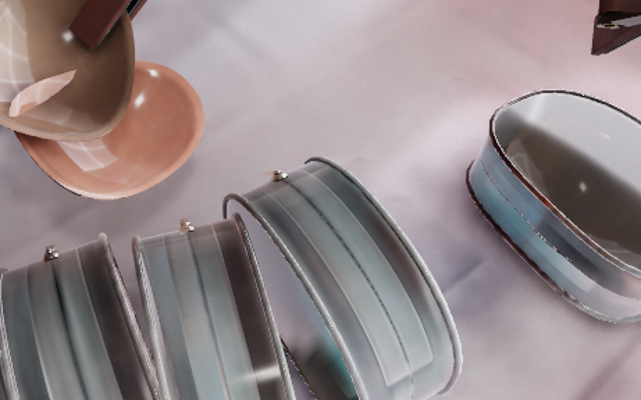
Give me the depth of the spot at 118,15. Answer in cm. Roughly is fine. 43 cm
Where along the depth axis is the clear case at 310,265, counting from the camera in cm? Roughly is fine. 34 cm
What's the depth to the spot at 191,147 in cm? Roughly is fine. 44 cm
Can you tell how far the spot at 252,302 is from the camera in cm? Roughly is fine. 32 cm
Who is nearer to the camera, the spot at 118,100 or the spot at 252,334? The spot at 252,334
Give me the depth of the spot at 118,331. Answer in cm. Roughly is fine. 31 cm
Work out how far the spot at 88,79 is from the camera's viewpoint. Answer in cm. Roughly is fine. 43 cm
